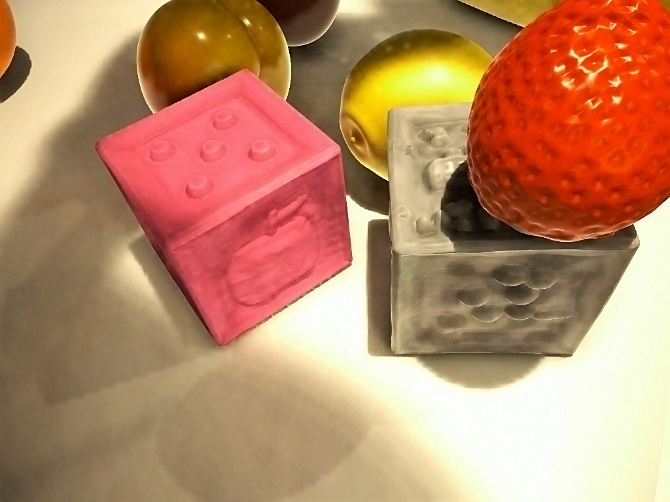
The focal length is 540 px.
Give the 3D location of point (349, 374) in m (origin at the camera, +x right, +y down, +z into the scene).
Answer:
(0.004, 0.038, 0.166)

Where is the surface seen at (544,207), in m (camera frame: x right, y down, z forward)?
(0.038, -0.008, 0.098)

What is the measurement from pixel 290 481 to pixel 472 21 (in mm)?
236

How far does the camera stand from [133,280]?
19.6 centimetres

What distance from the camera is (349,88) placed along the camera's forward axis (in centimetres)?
18.3

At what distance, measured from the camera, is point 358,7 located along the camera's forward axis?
295 millimetres

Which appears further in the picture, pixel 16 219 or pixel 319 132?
pixel 16 219

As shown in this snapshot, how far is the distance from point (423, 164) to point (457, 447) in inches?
3.09

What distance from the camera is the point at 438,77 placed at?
0.17 meters

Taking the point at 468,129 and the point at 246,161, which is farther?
the point at 246,161

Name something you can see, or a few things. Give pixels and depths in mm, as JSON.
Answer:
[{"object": "pink block", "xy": [237, 171], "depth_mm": 152}]

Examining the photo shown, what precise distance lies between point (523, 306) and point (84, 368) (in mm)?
137

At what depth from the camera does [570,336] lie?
15.5 centimetres

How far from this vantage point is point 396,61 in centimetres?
17.1

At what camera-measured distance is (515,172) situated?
0.319ft

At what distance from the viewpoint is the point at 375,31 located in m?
0.28

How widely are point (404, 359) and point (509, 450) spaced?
3.9 cm
